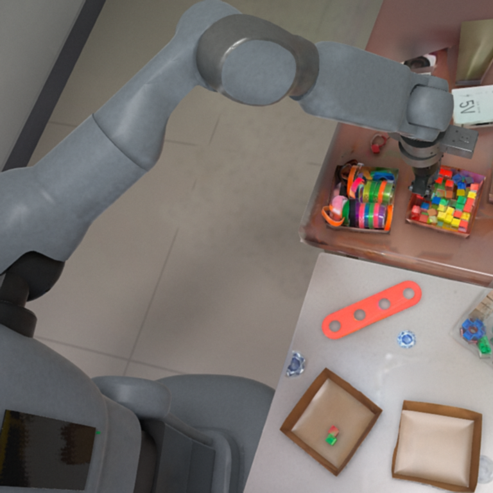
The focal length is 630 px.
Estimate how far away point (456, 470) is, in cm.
108.3
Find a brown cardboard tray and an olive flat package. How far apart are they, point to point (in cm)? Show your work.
Brown cardboard tray: at (321, 411), depth ≈ 115.4 cm
Olive flat package: at (479, 40), depth ≈ 138.6 cm
Gap in the image plane ≈ 82.4 cm
Depth gap = 138.6 - 115.4 = 23.2 cm
Total distance = √(gap in the image plane² + depth gap²) = √(82.4² + 23.2²) = 85.6 cm
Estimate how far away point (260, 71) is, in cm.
69.7
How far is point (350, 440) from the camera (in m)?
1.13
